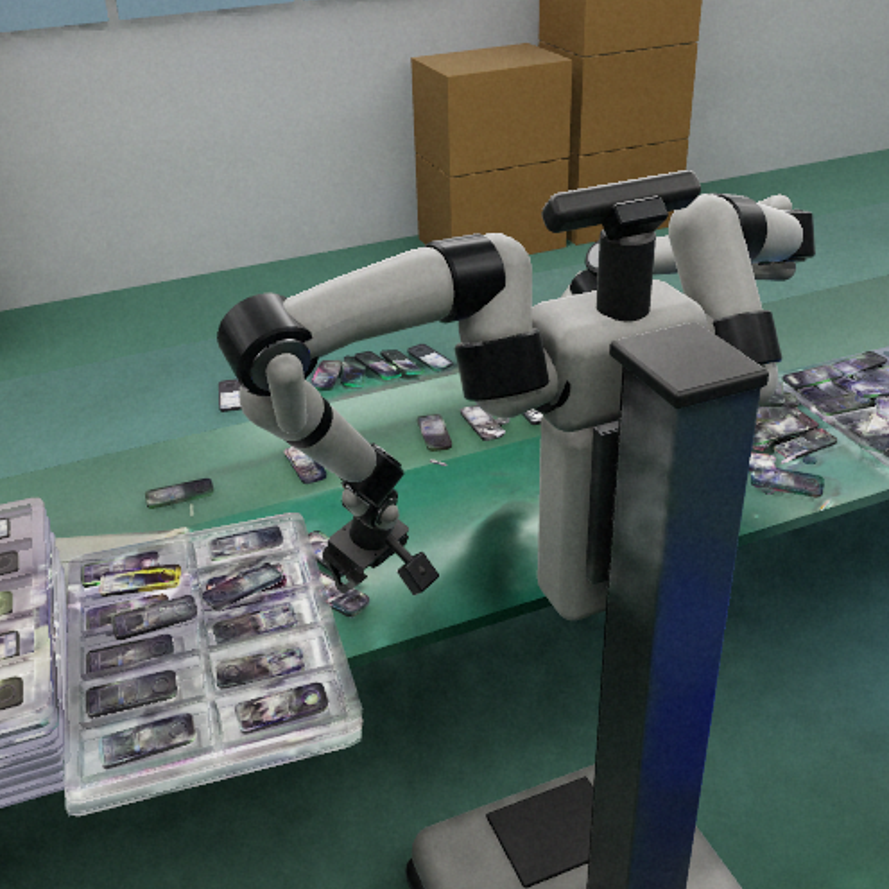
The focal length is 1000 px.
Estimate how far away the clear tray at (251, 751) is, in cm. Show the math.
Real size ≈ 34.5 cm
Opposite edges: (66, 797), (361, 727)
Size in the image = √((361 − 66)² + (797 − 727)²) = 303 px
Depth = focal length × real size ÷ size in the image = 1000 × 34.5 ÷ 303 = 113.9 cm
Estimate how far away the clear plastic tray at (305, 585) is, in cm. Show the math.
Real size ≈ 34.9 cm
Opposite edges: (66, 676), (331, 610)
Size in the image = √((331 − 66)² + (676 − 610)²) = 273 px
Depth = focal length × real size ÷ size in the image = 1000 × 34.9 ÷ 273 = 127.8 cm
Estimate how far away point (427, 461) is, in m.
1.76
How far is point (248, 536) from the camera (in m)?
1.53
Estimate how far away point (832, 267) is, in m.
2.41
